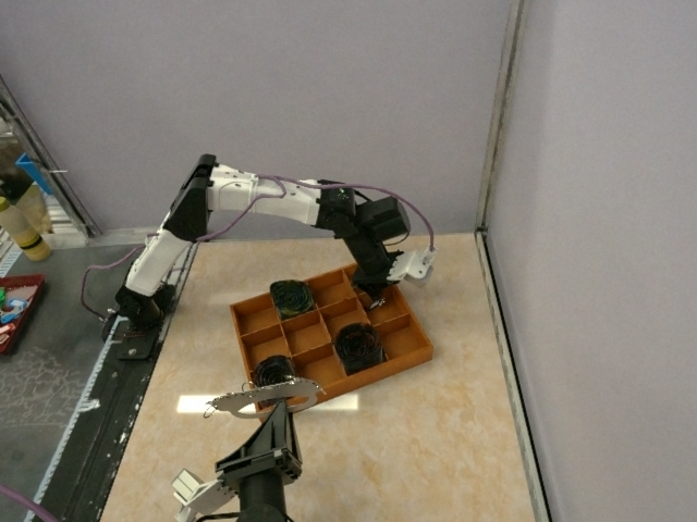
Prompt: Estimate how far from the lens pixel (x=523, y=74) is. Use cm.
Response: 84.9 centimeters.

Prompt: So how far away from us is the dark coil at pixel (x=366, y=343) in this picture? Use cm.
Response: 87.9 centimeters.

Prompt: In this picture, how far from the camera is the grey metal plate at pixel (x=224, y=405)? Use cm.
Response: 62.2 centimeters.

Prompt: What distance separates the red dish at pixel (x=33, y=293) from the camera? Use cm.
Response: 112.7 centimeters.

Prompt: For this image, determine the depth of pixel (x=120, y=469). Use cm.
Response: 81.9 centimeters.

